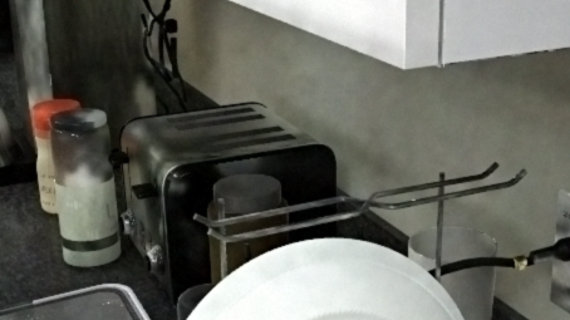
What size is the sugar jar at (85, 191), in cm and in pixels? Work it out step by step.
Physical size: about 22.2 cm
Endpoints: (76, 109), (94, 267)
Size in pixels = sqrt((94 - 76)^2 + (267 - 109)^2) = 159 px
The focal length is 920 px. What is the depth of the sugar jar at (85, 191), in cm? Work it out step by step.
Depth = focal length * physical size / size in pixels = 920 * 22.2 / 159 = 128.5 cm
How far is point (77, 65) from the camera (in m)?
1.607
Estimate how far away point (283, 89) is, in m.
1.407
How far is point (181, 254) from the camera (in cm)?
113.5
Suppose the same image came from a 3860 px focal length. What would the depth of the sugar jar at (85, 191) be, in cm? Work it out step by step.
Depth = focal length * physical size / size in pixels = 3860 * 22.2 / 159 = 538.9 cm
